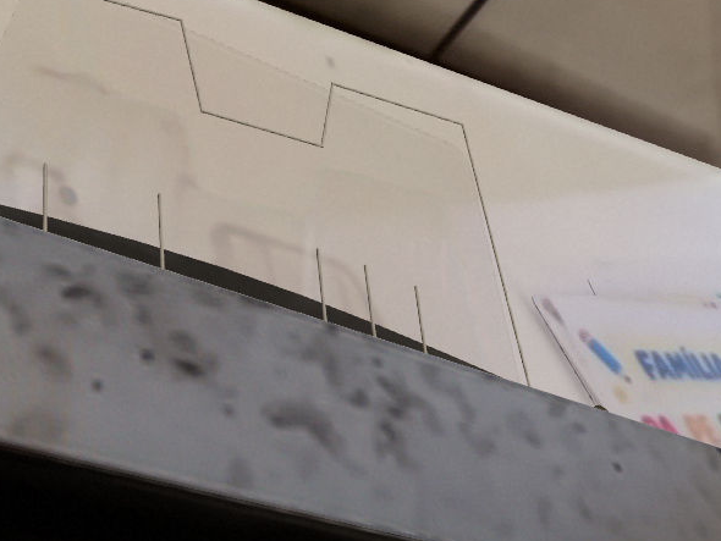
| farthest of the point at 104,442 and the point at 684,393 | point at 684,393 |
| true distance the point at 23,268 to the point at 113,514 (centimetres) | 5.7 |
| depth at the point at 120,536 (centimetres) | 26.0 |
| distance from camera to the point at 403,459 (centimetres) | 28.8 |
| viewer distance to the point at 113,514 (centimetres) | 25.4 |
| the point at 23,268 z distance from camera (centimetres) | 25.9 |
